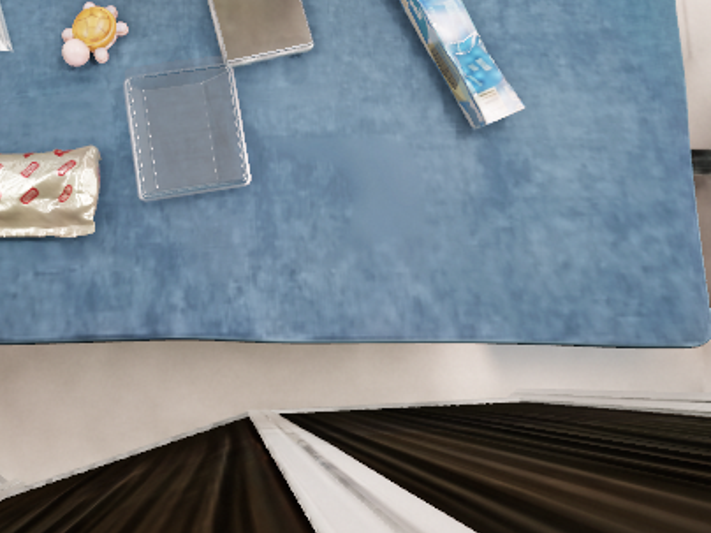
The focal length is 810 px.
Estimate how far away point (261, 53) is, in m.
0.90
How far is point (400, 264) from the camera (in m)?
0.87
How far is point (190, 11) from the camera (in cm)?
92.2
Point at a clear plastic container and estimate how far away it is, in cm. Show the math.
Position in the image: (173, 124)
Endpoints: (174, 60), (195, 193)
Size in the image = √((195 − 174)² + (193 − 60)²) = 135 px
Actual size ≈ 15.2 cm
Distance from the camera = focal length × actual size ÷ size in the image = 810 × 15.2 ÷ 135 = 91.2 cm
